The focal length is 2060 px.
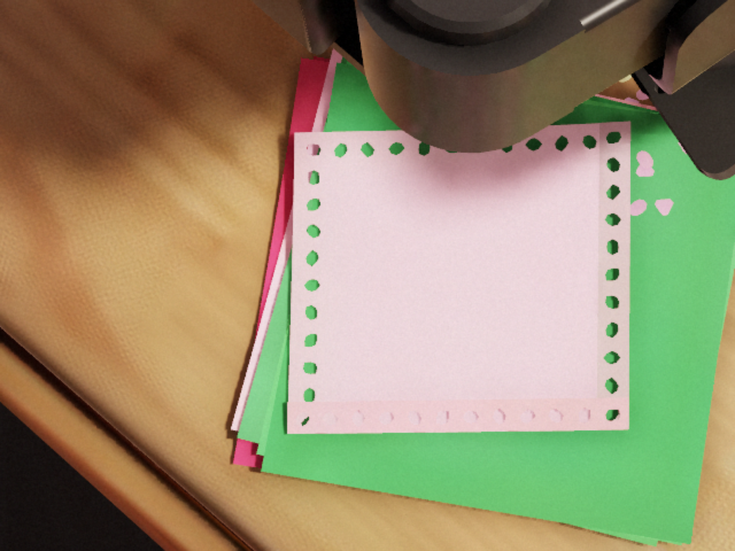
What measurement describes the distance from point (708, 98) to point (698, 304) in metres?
0.145

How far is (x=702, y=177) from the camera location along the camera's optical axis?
0.730m

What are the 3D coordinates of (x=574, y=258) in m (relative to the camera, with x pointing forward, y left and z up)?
(0.725, -0.073, 0.006)

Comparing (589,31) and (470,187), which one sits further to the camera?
(470,187)

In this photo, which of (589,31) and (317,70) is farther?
(317,70)

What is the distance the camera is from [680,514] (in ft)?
2.310

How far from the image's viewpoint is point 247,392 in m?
0.728

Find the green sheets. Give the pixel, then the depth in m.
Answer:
(267, 392), 0.725 m

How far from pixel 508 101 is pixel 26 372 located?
31.9 centimetres

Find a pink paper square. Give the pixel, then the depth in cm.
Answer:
[446, 249], 73.0 cm

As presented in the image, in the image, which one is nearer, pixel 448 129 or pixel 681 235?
pixel 448 129

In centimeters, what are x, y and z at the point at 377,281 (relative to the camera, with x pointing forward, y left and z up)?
(72.9, -0.3, -0.2)

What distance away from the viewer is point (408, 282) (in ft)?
2.389

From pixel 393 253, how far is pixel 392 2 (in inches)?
10.29

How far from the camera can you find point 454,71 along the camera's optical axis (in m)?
0.478

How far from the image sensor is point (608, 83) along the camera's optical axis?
52.9cm

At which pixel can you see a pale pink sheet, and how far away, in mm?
(287, 242), 740 mm

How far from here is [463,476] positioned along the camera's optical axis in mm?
712

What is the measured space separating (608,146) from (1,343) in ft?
0.772

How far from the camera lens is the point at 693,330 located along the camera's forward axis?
719 mm
